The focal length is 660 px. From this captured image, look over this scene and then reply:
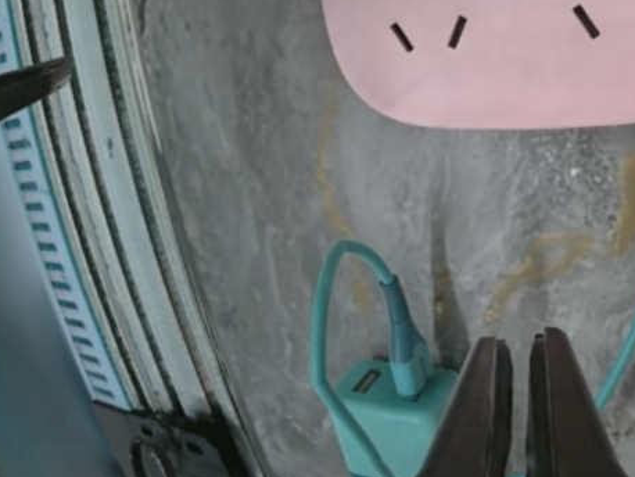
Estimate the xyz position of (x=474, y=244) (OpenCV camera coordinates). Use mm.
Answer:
(45, 2, 185)

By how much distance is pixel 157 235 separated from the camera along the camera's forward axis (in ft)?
0.929

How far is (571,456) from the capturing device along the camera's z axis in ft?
0.221

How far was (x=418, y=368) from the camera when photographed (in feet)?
0.629

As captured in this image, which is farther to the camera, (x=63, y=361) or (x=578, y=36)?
(x=63, y=361)

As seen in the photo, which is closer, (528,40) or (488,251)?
(528,40)

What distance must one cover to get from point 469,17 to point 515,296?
0.288 feet

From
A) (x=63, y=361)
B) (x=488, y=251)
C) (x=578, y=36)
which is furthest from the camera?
(x=63, y=361)

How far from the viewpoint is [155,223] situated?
0.282m

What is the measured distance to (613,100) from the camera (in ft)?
0.390

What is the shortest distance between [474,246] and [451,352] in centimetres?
4.1

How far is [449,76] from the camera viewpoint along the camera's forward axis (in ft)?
0.452

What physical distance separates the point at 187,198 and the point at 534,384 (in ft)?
0.628

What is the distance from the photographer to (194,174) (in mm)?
244

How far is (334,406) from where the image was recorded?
0.484 feet

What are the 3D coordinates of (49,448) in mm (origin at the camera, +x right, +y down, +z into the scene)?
(-211, 162, 466)

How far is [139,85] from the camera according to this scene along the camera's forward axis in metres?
0.245

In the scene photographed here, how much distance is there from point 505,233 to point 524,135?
30 millimetres

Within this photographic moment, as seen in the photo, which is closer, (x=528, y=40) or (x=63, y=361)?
(x=528, y=40)

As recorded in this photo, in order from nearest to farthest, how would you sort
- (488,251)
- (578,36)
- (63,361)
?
1. (578,36)
2. (488,251)
3. (63,361)

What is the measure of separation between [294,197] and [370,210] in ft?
0.097

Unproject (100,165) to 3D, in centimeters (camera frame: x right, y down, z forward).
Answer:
(-9.6, -2.9, 27.9)
